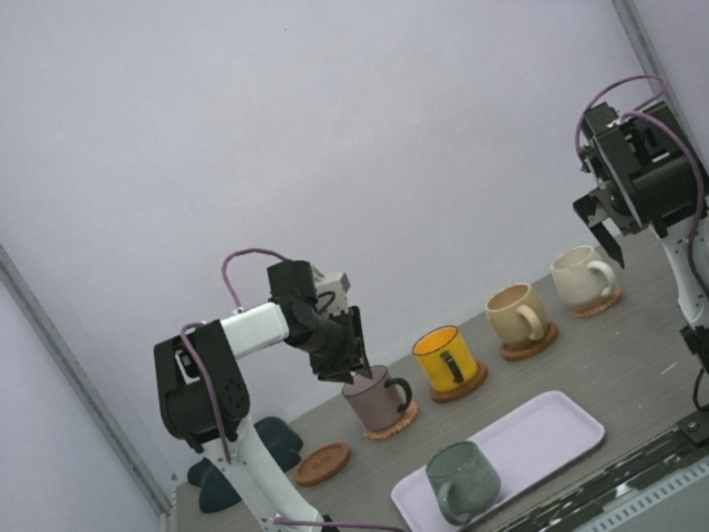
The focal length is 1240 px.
[request] Estimate the distance from the camera to the brown coaster at (543, 345). Answer in centimetres. Answer in JSON.
[reply] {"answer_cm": 207}
[request] Estimate the distance from the camera to the spot at pixel (388, 389). Answer in centimetres. Answer in JSON.
[reply] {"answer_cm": 208}
[request] Estimate the distance from the camera to the grey-green cup at (466, 483). Answer in centimetres. Answer in JSON.
[reply] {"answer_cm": 168}
[request] Estimate the distance from the camera to the purple cup at (367, 394). Answer in centimetres. Answer in JSON.
[reply] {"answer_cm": 206}
[request] Estimate the distance from the camera to the spot at pixel (521, 297). Answer in centimetres. Answer in JSON.
[reply] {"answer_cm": 215}
[request] Estimate the distance from the camera to the white cup at (585, 288). Answer in centimetres. Answer in JSON.
[reply] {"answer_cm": 208}
[request] What depth does the camera see the yellow cup at (451, 367) at? Answer in centimetres. Answer in JSON.
[reply] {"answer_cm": 203}
[request] What's the depth to the beige cup at (511, 309)? Answer in centimetres. Answer in JSON.
[reply] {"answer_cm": 206}
